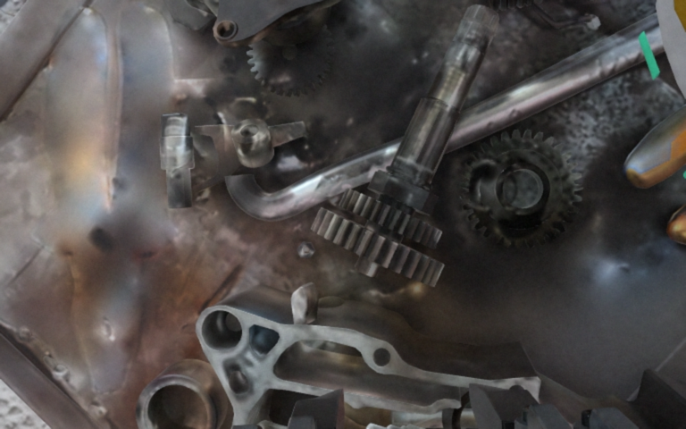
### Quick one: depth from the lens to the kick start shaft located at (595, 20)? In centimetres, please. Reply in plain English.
The kick start shaft located at (595, 20) sits about 30.2 cm away.

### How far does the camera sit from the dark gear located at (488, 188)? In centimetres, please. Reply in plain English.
Depth: 31.4 cm.

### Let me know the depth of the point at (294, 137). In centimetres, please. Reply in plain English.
About 32.5 cm from the camera.

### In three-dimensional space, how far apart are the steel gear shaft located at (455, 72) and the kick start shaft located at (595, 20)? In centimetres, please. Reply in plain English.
About 7.2 cm, straight-line.

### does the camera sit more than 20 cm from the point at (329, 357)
yep

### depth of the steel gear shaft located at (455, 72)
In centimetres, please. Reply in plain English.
It's roughly 29.0 cm from the lens.

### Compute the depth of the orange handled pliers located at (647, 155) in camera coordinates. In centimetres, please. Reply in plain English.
It's roughly 29.2 cm from the lens.

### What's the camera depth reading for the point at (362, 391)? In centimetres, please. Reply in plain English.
27.5 cm, roughly.

